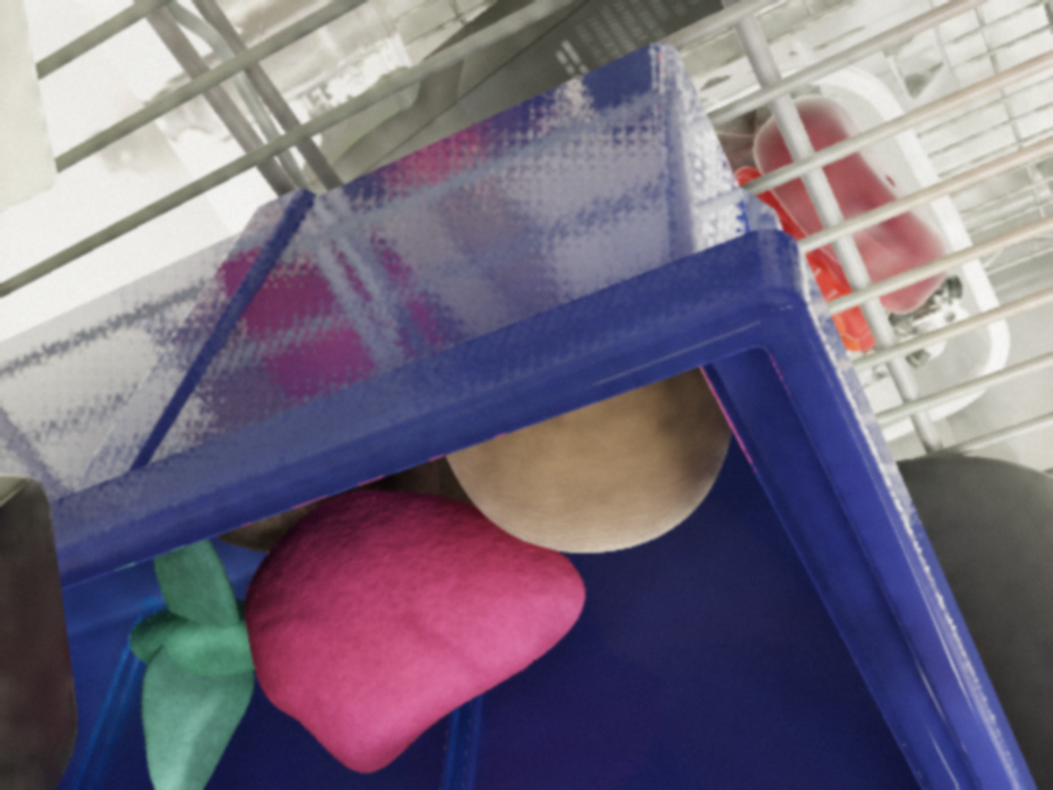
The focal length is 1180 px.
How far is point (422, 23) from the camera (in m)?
1.012
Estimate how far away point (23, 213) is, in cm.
115.7
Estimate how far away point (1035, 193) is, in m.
0.922
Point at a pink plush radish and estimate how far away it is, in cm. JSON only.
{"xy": [392, 641], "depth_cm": 24.4}
